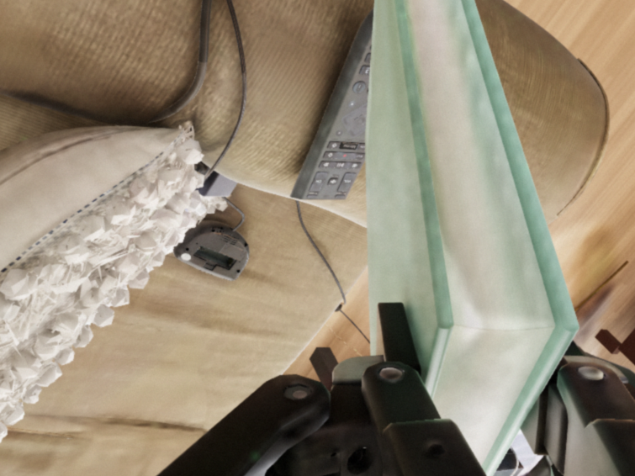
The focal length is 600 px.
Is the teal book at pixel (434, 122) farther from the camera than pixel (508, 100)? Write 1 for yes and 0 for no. 0
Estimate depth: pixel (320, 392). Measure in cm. 11.5
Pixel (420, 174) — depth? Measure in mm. 136
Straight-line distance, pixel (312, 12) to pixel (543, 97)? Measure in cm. 25.9
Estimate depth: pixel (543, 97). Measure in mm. 535
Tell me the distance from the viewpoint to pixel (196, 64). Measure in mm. 376
